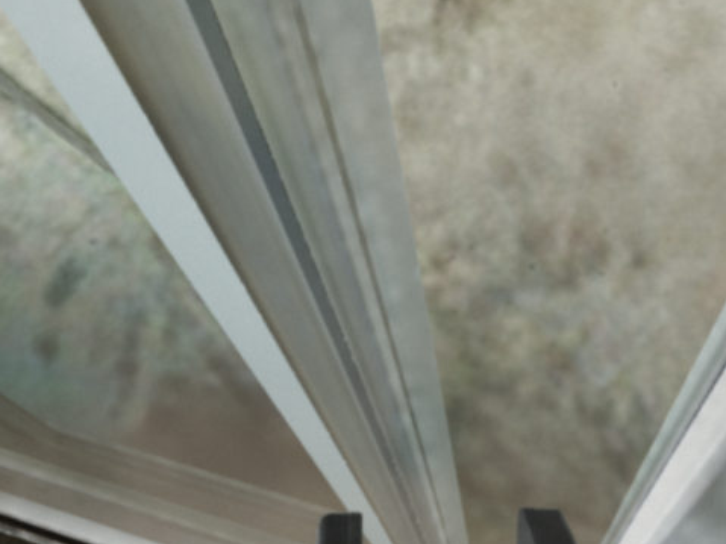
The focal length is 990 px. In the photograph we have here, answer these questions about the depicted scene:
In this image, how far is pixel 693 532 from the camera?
191mm

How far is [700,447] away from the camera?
6.51 inches

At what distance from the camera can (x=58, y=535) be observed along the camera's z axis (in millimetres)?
1130

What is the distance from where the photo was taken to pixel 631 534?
26.6 centimetres

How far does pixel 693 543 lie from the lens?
198 mm
